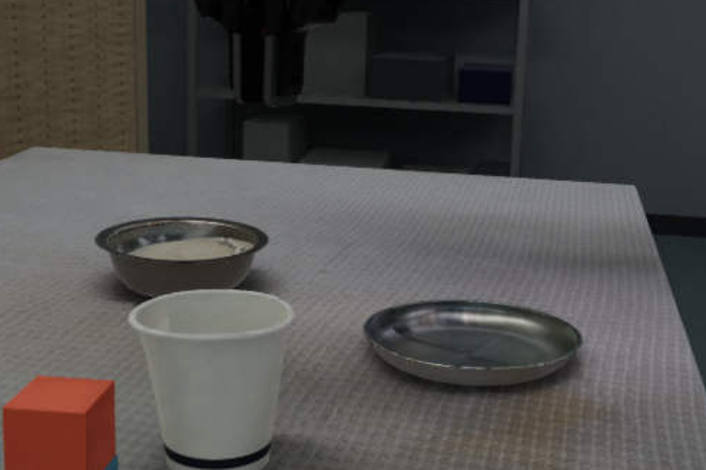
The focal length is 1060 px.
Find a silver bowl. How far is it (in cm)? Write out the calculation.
Location: (132, 235)
Endpoints: (112, 261), (266, 245)
Size in pixels = √((266 - 112)² + (261 - 245)²) = 155 px
Actual size ≈ 11.5 cm
Distance = focal length · actual size / size in pixels = 1060 · 11.5 / 155 = 78.6 cm
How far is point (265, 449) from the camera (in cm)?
53.3
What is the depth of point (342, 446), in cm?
56.5
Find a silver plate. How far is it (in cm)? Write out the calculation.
Location: (481, 340)
Endpoints: (371, 342), (582, 342)
Size in pixels = 582 - 371 = 211 px
Actual size ≈ 13.8 cm
Distance = focal length · actual size / size in pixels = 1060 · 13.8 / 211 = 69.3 cm
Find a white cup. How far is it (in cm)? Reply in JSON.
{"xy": [215, 347], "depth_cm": 49.2}
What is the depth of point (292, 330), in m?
0.744
